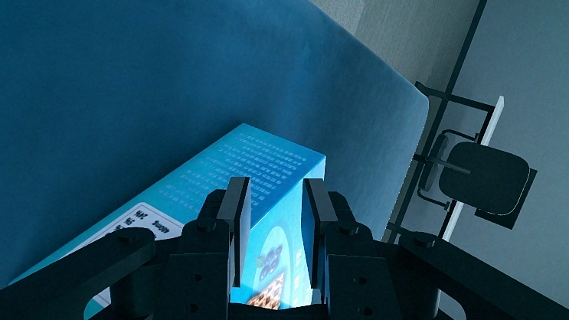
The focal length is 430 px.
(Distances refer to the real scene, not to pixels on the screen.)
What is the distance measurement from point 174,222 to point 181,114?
0.169ft

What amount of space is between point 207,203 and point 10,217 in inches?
2.69

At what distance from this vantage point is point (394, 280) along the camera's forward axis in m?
0.106

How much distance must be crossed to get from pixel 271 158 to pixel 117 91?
0.082 meters

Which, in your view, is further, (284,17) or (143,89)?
(284,17)

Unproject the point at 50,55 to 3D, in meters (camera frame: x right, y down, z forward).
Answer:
(-0.075, -0.033, 0.136)

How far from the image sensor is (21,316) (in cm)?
7.7

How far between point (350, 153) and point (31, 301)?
14.66 inches

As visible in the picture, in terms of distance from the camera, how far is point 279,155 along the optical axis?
21.9 cm

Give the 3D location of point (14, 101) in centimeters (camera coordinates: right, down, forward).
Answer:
(-8.4, -1.8, 13.2)

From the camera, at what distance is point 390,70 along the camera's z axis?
0.448 m

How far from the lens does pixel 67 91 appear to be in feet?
0.478

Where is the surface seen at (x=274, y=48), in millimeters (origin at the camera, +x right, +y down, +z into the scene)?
(-6, -64, 246)

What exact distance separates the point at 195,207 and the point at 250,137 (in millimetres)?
60

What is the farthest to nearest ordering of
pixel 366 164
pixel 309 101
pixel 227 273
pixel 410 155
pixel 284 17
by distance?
pixel 410 155 → pixel 366 164 → pixel 309 101 → pixel 284 17 → pixel 227 273

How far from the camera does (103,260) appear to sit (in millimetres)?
95

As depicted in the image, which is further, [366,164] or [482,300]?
[366,164]

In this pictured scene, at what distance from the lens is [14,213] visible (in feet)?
0.476

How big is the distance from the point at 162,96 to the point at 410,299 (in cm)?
13.0

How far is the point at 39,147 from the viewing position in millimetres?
144

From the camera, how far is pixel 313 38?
281 mm

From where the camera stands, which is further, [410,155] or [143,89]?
[410,155]

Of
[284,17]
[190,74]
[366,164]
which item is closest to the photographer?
[190,74]
